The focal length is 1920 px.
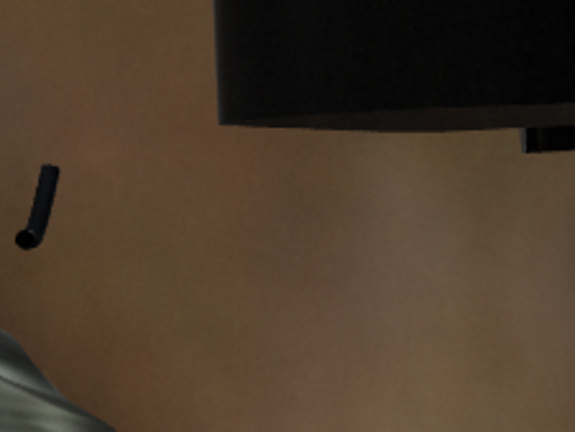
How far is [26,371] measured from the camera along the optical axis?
172 mm

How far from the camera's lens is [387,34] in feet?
0.141

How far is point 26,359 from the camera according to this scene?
175 millimetres

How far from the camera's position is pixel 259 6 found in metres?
0.045
